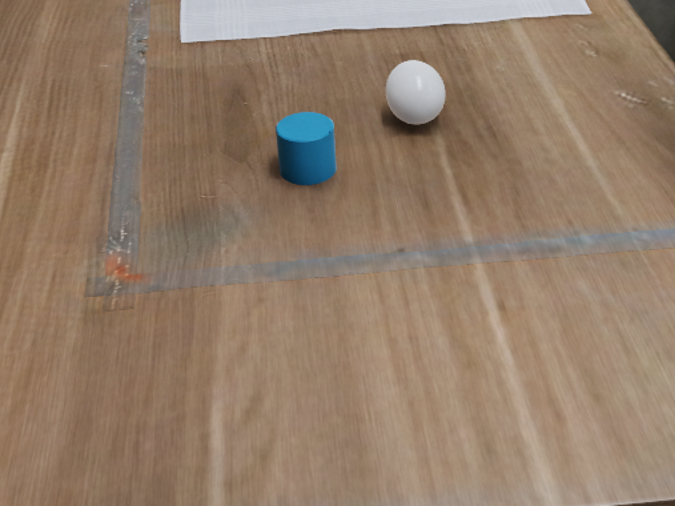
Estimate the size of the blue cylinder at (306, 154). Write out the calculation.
Real size ~ 5.6 cm
Edge pixels: (303, 112), (309, 185)
Apparent size = sqrt((309 - 303)**2 + (185 - 112)**2) = 73 px
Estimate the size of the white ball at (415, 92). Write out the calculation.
Real size ~ 5.1 cm
Edge pixels: (415, 60), (415, 123)
Apparent size = 123 - 60 = 63 px
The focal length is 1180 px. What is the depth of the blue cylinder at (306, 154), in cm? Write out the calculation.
Depth = focal length * real size / apparent size = 1180 * 5.6 / 73 = 90.5 cm
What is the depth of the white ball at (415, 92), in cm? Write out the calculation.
Depth = focal length * real size / apparent size = 1180 * 5.1 / 63 = 95.5 cm
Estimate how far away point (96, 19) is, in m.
1.155
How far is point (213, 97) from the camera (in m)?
0.998
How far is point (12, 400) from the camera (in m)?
0.691
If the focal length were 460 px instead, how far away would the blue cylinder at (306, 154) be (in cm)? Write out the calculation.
Depth = focal length * real size / apparent size = 460 * 5.6 / 73 = 35.3 cm
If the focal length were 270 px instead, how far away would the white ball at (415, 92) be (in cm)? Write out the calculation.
Depth = focal length * real size / apparent size = 270 * 5.1 / 63 = 21.9 cm
